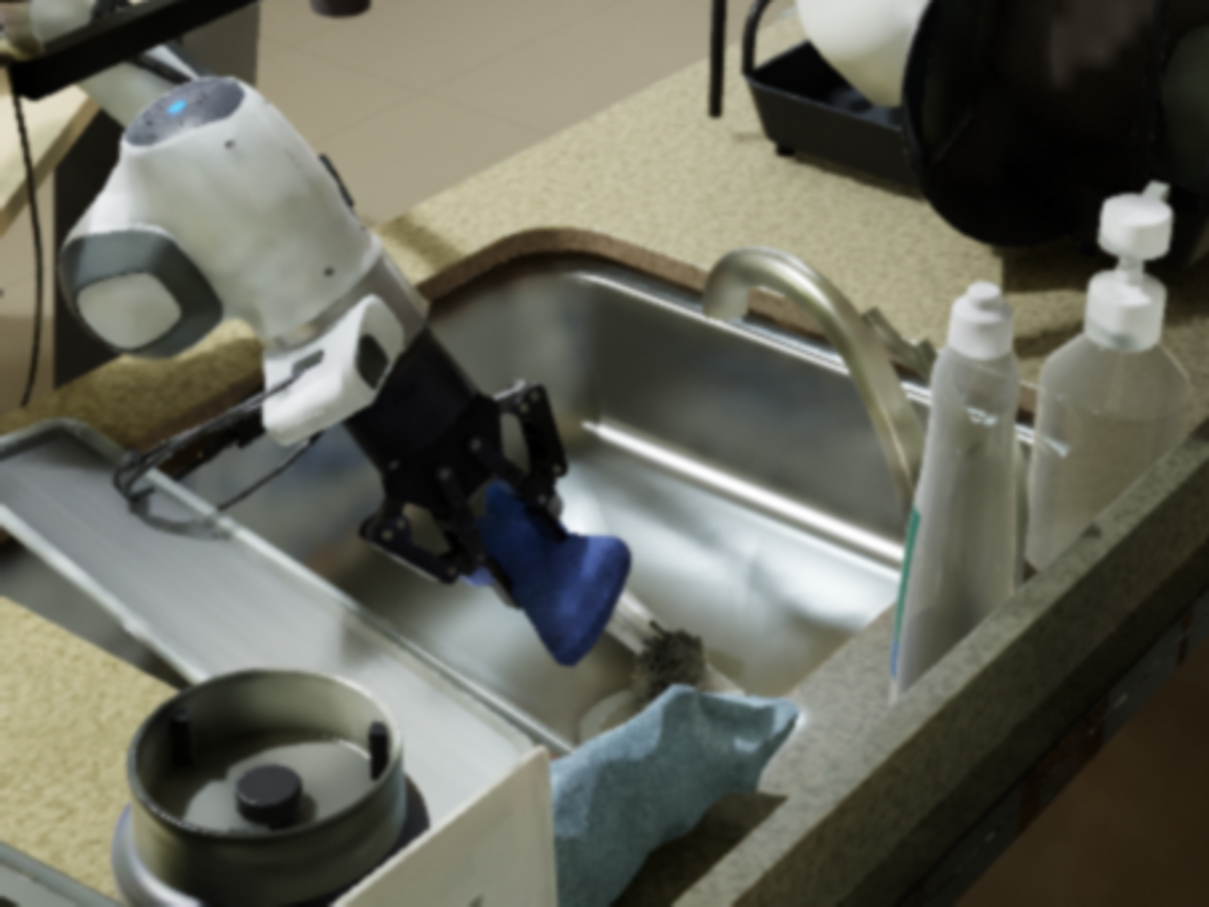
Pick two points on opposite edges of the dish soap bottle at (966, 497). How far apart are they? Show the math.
Physical span ~ 4.8 cm
Endpoints: (915, 490), (1014, 505)
Apparent span = sqrt((1014 - 915)**2 + (505 - 490)**2) = 100 px
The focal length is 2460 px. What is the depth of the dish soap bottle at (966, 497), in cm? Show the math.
Depth = focal length * physical span / apparent span = 2460 * 4.8 / 100 = 118.1 cm
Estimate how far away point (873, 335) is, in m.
1.267
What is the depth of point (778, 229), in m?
1.708
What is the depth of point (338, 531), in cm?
162.3
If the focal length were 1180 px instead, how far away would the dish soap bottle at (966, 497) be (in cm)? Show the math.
Depth = focal length * physical span / apparent span = 1180 * 4.8 / 100 = 56.6 cm
